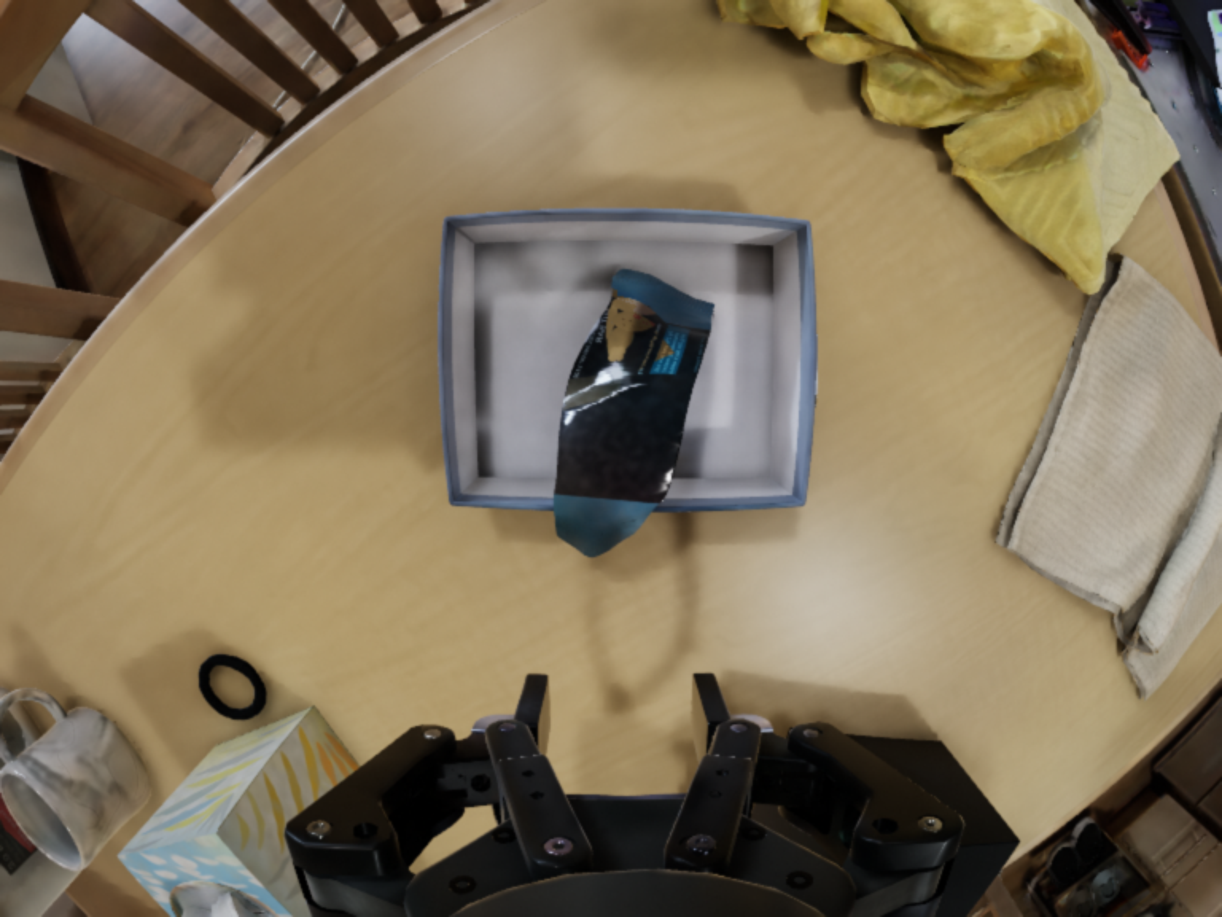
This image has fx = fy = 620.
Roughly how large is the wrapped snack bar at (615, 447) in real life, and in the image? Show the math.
True span ≈ 13.6 cm
Opposite edges: (587, 557), (659, 278)
Apparent span = √((659 − 587)² + (557 − 278)²) = 288 px
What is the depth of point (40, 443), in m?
0.31
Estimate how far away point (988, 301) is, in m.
0.30
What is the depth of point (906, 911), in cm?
9.4
